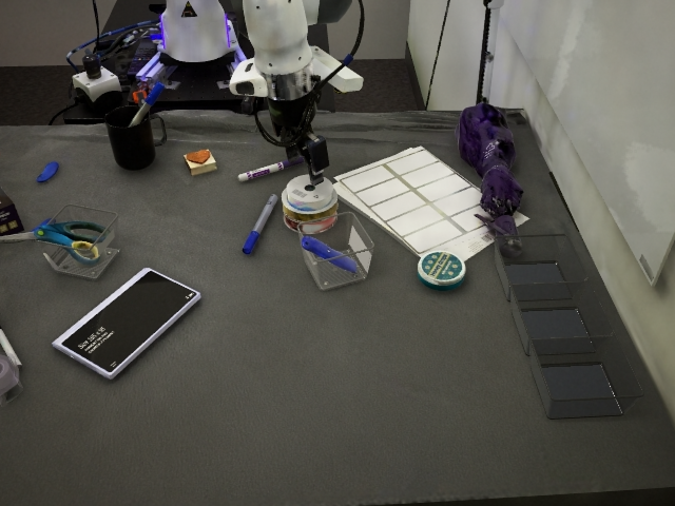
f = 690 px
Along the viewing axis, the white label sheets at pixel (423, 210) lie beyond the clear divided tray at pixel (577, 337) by 29.5 centimetres.
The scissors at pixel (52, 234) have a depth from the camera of 110.1 centimetres.
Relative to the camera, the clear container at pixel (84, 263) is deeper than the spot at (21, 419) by 16.3 centimetres.
